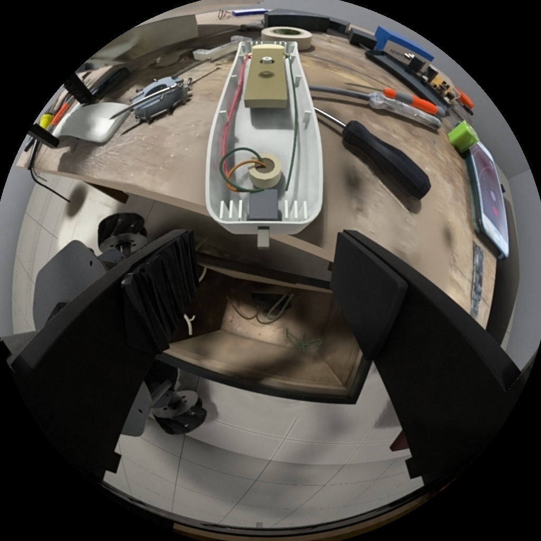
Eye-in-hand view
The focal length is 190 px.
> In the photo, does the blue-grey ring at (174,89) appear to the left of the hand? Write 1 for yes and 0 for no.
1
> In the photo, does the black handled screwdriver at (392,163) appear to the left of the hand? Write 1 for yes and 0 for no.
0
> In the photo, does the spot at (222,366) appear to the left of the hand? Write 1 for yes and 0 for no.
1
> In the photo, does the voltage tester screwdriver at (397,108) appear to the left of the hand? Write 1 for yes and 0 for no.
0
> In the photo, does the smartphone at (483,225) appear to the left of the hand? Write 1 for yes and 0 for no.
0
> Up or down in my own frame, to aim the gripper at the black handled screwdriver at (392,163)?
up
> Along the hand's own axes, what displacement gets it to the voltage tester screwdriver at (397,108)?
right 11.4 cm, up 11.7 cm, forward 7.3 cm
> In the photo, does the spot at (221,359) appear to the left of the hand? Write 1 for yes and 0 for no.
1
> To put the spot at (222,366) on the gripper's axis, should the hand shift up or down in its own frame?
down
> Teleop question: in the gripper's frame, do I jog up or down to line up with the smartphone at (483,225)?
up
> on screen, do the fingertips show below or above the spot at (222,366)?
above
